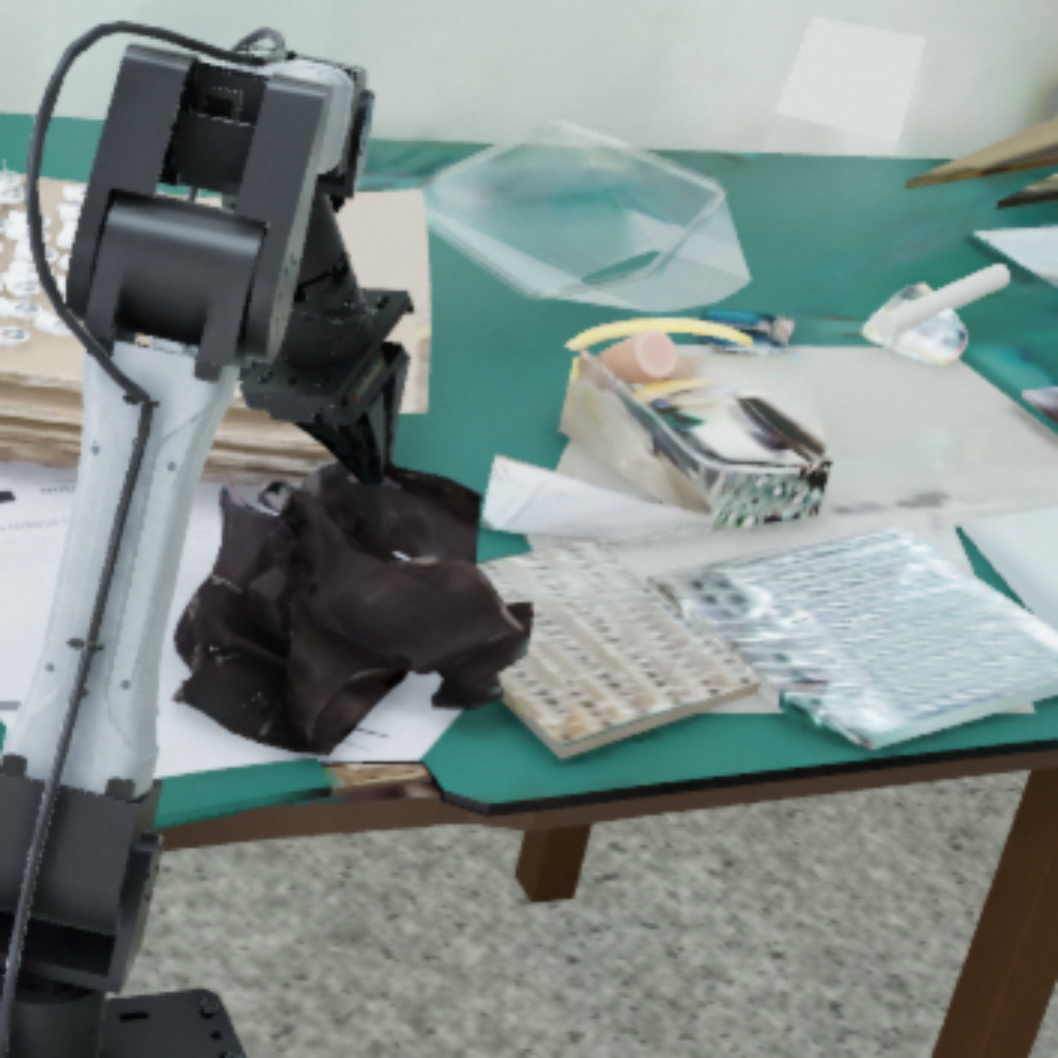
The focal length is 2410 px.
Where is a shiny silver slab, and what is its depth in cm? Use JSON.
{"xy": [846, 657], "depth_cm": 157.1}
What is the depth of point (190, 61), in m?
1.05
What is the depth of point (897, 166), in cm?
257.8
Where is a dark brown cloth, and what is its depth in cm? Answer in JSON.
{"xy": [283, 678], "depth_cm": 143.1}
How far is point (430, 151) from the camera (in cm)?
235.3
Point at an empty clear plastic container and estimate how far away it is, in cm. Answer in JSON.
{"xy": [555, 199], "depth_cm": 209.9}
